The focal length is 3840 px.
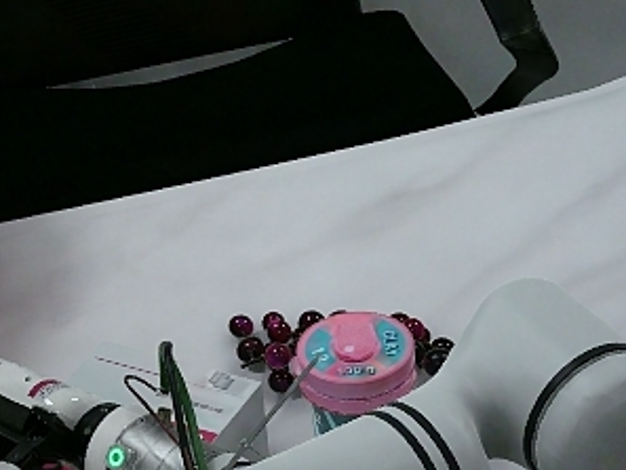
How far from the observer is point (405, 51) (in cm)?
346.5

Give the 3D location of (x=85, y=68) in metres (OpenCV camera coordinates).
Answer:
(-0.208, -0.152, 3.503)

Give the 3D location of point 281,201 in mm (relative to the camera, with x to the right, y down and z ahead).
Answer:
(-23, -25, 2803)

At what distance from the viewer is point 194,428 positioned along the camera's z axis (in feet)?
7.419

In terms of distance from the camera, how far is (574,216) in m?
2.760

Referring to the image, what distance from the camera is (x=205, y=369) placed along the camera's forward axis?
254.3 centimetres

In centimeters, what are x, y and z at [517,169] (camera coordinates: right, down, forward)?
(14.9, -4.8, 281.2)

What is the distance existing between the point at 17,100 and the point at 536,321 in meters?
1.579

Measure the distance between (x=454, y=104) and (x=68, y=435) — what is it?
1122mm

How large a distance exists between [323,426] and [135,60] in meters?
1.072

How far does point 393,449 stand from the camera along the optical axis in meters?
1.847

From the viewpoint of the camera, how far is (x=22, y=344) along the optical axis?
8.811 feet

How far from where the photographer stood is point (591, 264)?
2711mm

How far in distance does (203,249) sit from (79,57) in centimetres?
76.2

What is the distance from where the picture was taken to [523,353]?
6.261 feet

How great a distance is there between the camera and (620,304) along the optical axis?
267.1 cm
